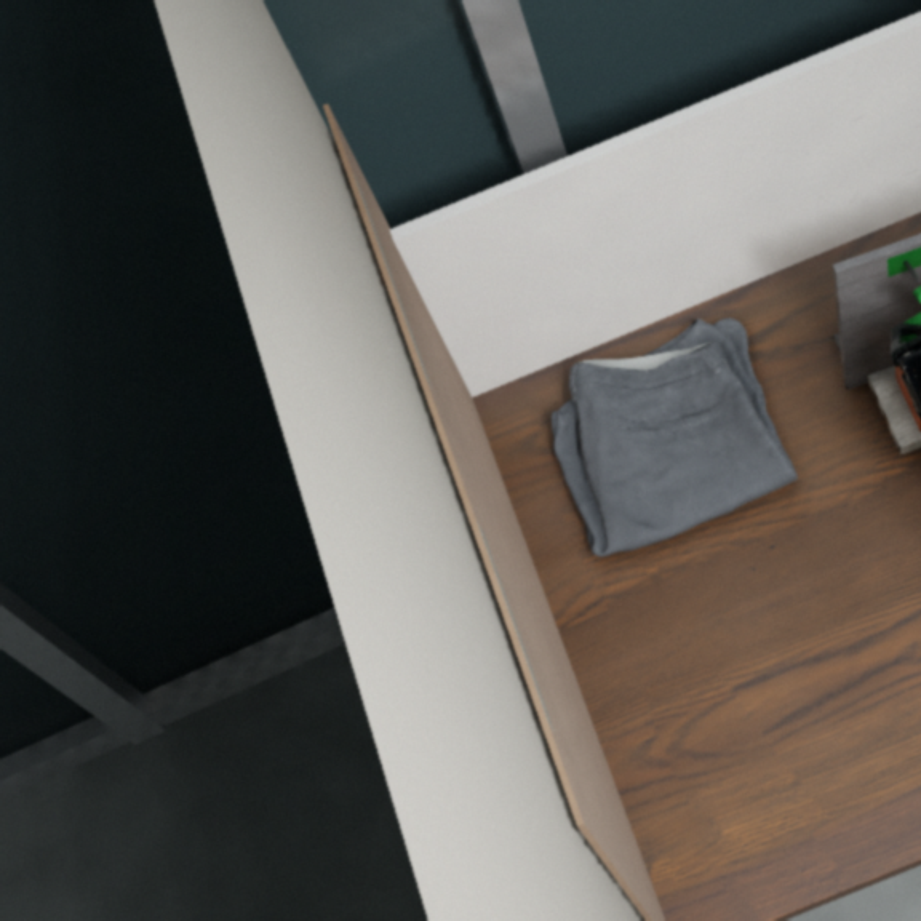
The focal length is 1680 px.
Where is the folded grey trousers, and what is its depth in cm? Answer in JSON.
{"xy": [699, 461], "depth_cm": 218.3}
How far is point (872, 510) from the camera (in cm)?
214.5
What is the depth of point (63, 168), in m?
1.90
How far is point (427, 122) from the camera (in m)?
2.07
